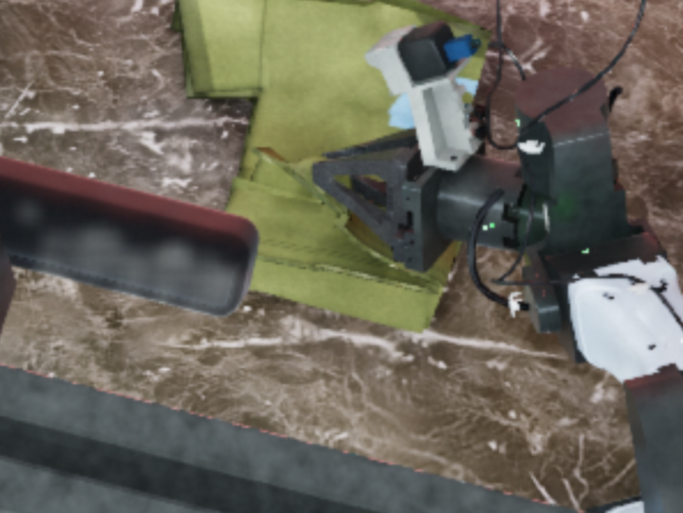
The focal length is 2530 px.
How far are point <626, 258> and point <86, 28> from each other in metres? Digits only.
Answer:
0.52
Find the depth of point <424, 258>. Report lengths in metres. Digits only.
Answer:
1.61
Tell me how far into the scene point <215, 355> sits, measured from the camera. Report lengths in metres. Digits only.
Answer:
1.77
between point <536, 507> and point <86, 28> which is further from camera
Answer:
point <86, 28>
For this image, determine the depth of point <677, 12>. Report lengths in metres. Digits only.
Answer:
1.86
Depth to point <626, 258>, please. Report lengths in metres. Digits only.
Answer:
1.51
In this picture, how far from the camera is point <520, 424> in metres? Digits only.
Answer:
1.76
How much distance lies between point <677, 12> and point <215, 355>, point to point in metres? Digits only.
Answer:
0.43
